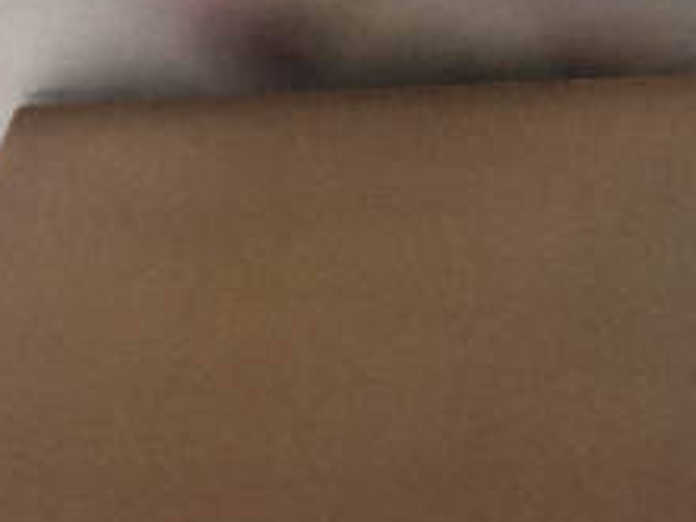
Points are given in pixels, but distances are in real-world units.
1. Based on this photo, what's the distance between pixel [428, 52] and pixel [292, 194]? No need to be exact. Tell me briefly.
Approximately 2 cm.
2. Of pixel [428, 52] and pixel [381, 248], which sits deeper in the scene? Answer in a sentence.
Pixel [428, 52] is farther.
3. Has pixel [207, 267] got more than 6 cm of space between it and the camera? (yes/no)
Yes.
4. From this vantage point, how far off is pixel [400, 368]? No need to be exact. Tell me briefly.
10 cm from the camera.
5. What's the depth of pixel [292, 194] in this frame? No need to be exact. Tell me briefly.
Depth: 12 cm.
